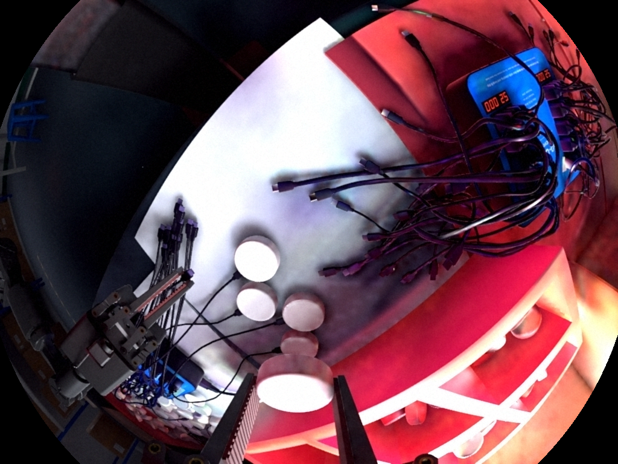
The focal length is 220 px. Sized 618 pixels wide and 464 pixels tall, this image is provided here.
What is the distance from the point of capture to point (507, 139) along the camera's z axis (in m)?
0.116

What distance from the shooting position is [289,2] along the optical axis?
661mm

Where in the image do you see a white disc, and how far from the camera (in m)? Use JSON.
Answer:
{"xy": [304, 315], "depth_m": 0.246}

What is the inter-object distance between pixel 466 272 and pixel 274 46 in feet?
3.532

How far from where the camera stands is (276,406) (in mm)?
116

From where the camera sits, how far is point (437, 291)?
21.6 cm

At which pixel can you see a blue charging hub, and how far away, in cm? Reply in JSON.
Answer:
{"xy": [527, 123], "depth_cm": 9.4}

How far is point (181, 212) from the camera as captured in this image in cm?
22.6

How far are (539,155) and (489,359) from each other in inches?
10.07

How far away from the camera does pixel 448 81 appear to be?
16.6 cm

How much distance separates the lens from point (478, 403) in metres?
0.132

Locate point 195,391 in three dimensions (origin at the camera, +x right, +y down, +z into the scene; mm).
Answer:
(-248, 350, 360)

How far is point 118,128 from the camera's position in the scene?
2.956 ft

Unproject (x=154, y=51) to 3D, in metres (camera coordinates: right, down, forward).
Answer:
(-0.274, -0.319, 0.237)

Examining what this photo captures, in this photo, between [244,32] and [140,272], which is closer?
[140,272]

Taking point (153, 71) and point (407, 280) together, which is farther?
point (153, 71)

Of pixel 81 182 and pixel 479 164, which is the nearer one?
pixel 479 164

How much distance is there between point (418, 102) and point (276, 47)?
0.929 meters

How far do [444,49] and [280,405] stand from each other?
0.353 meters
